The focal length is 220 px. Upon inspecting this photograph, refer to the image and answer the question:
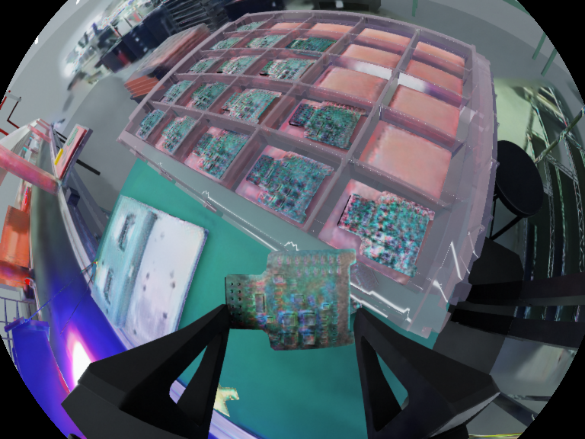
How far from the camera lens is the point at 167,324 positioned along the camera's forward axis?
0.21 metres

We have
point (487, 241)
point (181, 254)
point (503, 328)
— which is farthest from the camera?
point (487, 241)

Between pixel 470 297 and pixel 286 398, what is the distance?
28.97 inches

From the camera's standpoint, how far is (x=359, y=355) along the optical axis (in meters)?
0.09

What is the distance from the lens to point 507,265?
0.58m

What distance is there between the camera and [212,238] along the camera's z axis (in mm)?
241

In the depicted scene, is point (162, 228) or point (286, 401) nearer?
point (286, 401)

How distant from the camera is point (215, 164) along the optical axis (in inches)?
8.15

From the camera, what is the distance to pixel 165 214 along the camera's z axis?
0.854 ft

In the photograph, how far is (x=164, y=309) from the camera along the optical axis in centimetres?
21.9

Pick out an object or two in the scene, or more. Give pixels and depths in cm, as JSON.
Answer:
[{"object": "circuit board", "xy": [310, 289], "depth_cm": 10.6}]

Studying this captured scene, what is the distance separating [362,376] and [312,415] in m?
0.15

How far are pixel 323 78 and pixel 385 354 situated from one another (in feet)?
0.89

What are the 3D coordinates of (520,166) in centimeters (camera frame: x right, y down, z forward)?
(82.6, -19.2, 45.1)

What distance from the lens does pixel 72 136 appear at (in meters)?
0.62

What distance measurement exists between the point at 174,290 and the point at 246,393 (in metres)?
0.15

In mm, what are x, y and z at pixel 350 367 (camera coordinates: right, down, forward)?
(54, 140, 167)

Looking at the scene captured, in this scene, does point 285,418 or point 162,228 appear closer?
point 285,418
